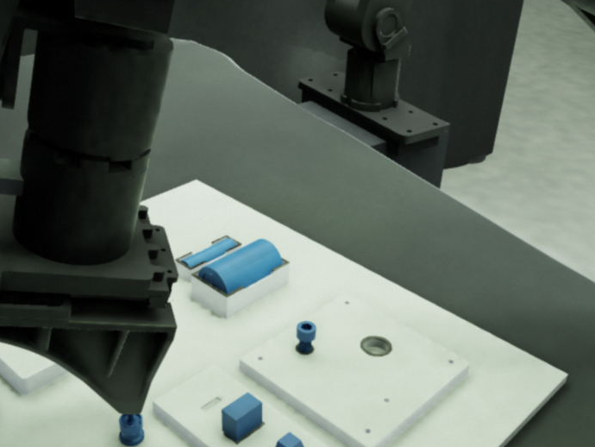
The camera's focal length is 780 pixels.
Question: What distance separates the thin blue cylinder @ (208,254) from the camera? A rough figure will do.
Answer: Around 61 centimeters

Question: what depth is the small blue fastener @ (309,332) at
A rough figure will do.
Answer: Around 51 centimeters

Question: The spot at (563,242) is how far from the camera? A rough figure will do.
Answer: Around 216 centimeters

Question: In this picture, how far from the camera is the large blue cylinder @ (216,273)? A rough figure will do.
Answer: Around 56 centimeters

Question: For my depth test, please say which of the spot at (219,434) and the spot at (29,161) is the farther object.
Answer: The spot at (219,434)

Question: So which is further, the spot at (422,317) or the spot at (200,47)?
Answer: The spot at (200,47)

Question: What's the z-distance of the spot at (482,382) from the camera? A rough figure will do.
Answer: Around 52 centimeters

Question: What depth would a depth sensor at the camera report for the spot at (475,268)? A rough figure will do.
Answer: Around 65 centimeters

